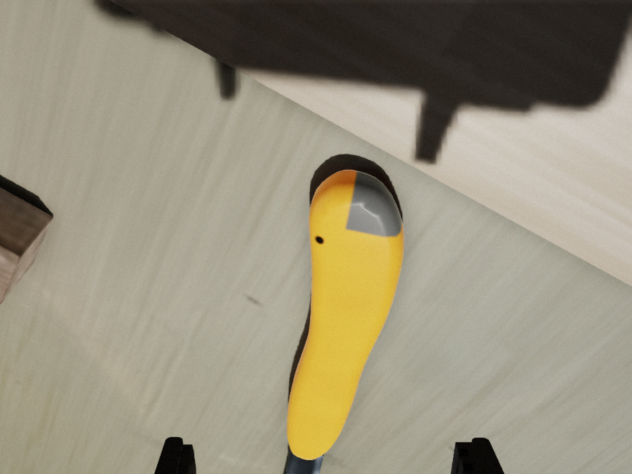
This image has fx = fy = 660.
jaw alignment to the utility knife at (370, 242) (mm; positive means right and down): +19, -5
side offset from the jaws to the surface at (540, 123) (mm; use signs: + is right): +65
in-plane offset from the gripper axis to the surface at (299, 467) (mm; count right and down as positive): -4, +132
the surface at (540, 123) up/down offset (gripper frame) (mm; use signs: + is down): -52
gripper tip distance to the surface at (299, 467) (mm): 185
